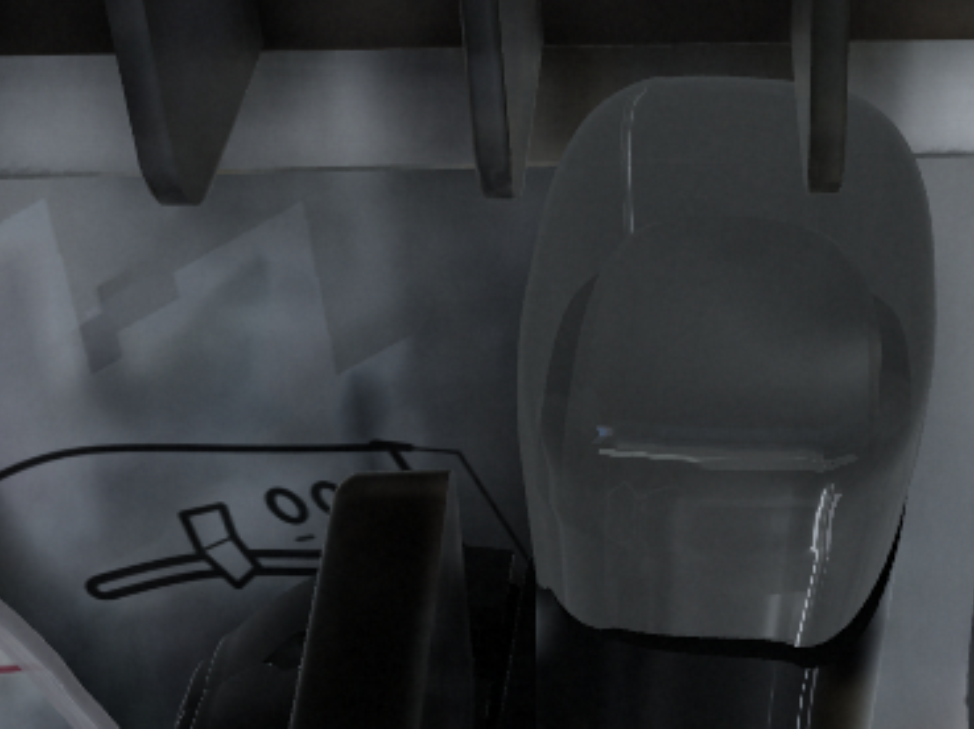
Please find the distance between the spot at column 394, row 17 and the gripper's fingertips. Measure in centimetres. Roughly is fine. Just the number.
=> 4
